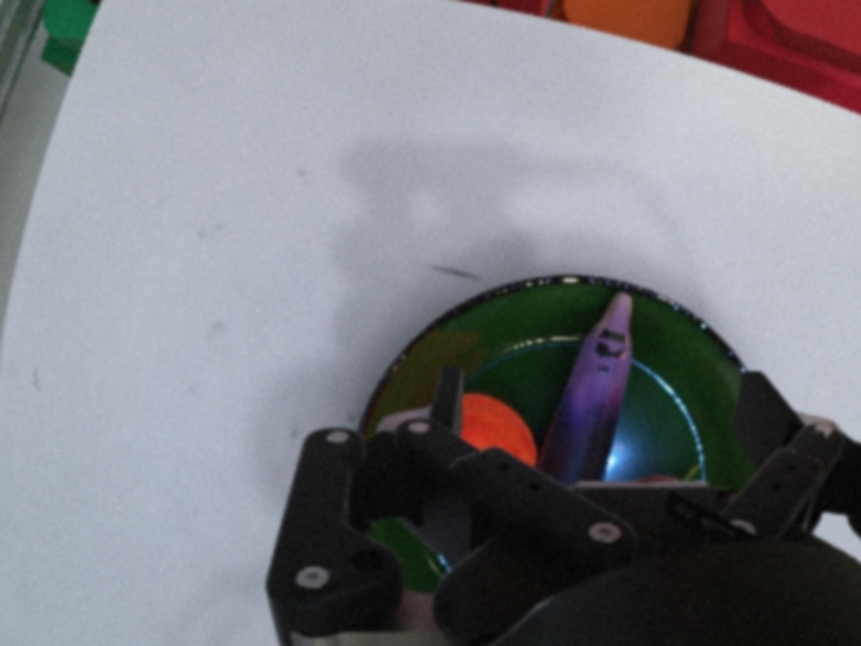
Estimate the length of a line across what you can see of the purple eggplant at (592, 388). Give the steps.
Real size: about 2.8 cm
Edge pixels: (569, 381), (622, 398)
Size in pixels = sqrt((622 - 569)^2 + (398 - 381)^2) = 56 px
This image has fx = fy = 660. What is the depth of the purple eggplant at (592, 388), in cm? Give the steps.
Distance from the camera = focal length * real size / size in pixels = 660 * 2.8 / 56 = 33.0 cm
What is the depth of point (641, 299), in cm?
32.3
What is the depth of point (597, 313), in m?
0.334
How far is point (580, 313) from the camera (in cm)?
33.5
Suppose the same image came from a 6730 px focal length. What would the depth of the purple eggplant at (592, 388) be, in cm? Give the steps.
Distance from the camera = focal length * real size / size in pixels = 6730 * 2.8 / 56 = 336.5 cm
